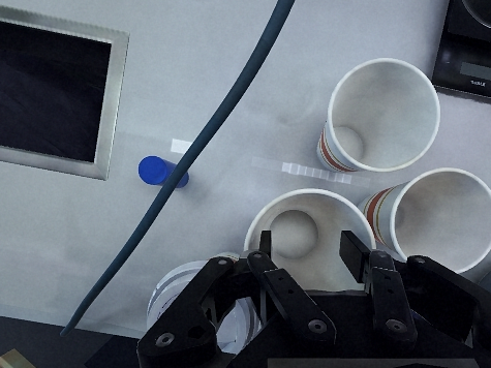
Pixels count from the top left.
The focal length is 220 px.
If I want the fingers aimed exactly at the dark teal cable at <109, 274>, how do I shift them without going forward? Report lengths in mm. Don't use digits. Left one hundred seventy-two millimetres, then down forty millimetres.
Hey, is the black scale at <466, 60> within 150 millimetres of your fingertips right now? No.
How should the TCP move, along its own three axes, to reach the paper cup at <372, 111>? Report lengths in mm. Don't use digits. Right eighty-two millimetres, then up one hundred five millimetres, then forward ninety-five millimetres.
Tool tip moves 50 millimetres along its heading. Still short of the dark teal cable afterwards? No.
